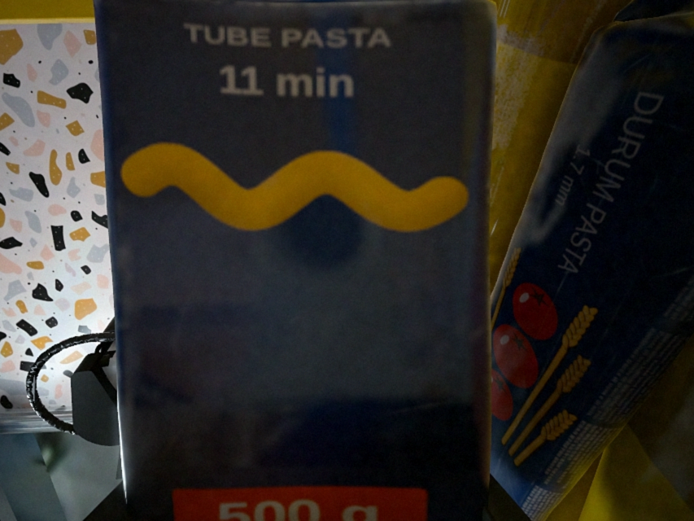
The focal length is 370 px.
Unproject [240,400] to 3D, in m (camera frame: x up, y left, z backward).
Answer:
(-0.026, 0.020, -0.067)

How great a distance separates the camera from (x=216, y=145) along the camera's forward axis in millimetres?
62

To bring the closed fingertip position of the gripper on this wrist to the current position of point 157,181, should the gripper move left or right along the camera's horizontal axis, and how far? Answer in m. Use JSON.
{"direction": "left", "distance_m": 0.023}

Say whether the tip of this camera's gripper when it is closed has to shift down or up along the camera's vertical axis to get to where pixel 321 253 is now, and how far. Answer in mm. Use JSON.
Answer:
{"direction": "up", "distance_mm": 50}

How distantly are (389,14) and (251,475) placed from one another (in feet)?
0.277

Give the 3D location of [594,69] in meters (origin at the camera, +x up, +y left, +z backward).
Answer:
(0.063, -0.081, -0.126)

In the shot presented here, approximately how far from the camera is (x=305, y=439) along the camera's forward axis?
0.068m

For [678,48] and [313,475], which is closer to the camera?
[313,475]

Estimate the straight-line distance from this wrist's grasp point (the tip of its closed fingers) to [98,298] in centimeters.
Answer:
84.4

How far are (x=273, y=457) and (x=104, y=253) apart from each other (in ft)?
2.694

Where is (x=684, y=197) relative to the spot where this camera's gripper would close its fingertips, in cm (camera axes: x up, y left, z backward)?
(6.6, -10.1, -0.6)

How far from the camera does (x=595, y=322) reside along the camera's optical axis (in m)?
0.134

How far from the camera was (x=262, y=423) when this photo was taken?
67 mm

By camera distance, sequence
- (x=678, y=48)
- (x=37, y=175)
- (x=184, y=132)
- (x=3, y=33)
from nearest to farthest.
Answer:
(x=184, y=132)
(x=678, y=48)
(x=3, y=33)
(x=37, y=175)

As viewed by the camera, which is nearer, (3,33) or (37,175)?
(3,33)

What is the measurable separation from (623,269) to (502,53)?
0.383 ft

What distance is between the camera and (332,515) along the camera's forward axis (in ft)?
0.229

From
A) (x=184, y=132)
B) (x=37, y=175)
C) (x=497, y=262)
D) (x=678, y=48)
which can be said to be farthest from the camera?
(x=37, y=175)

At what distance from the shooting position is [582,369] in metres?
0.140

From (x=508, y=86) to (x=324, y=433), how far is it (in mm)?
172

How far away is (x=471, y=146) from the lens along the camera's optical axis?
6.4 centimetres

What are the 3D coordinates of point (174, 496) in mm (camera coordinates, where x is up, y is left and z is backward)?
(-44, 32, -67)

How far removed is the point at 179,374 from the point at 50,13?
30.2 cm

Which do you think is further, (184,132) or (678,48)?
(678,48)

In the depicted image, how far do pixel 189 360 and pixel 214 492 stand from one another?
1.01 inches

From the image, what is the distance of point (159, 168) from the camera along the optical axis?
61mm

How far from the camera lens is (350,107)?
0.205 ft
